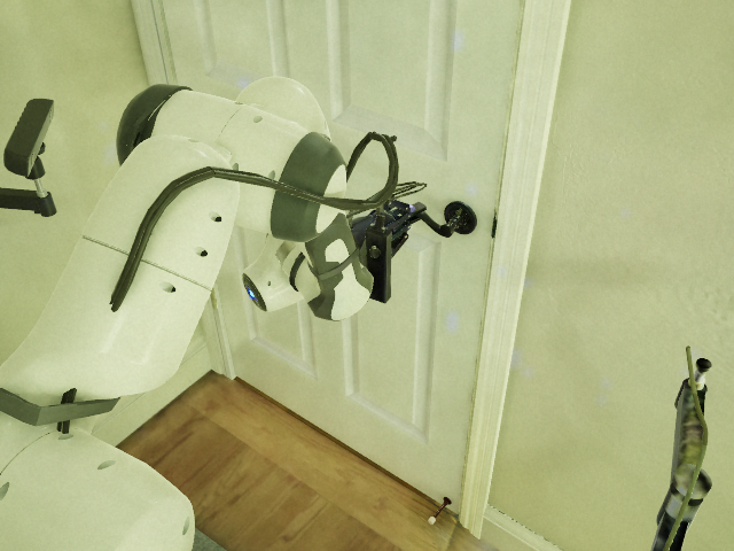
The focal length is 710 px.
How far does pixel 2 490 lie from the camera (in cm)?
50.4

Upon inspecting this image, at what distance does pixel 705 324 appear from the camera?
1079 mm

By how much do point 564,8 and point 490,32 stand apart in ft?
0.431

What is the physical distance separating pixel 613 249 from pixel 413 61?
0.437 m

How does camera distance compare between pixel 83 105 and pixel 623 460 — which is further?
pixel 83 105

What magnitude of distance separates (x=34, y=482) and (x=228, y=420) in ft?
5.298

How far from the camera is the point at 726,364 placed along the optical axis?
1.093m

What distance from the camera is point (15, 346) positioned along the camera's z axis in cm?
161.5

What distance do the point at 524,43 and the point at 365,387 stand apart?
998mm

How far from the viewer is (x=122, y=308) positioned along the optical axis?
520mm

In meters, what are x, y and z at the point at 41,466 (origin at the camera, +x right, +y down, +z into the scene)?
(-0.231, 0.136, 0.508)

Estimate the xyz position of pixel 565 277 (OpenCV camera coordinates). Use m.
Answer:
(0.333, 0.003, 1.197)

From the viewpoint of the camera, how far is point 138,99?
2.114 feet

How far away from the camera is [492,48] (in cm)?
106.0

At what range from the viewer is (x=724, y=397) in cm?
112.8

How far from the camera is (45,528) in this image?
48.1 cm

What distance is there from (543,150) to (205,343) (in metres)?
1.378

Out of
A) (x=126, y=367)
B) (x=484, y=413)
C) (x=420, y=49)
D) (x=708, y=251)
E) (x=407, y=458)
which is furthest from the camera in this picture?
(x=407, y=458)

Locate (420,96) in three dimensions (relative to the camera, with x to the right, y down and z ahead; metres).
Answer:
(0.089, -0.297, 1.190)

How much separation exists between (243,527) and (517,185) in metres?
1.169

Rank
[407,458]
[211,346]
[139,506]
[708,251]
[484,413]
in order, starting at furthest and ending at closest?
1. [211,346]
2. [407,458]
3. [484,413]
4. [708,251]
5. [139,506]

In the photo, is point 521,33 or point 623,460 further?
point 623,460

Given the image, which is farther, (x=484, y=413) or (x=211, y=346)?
(x=211, y=346)
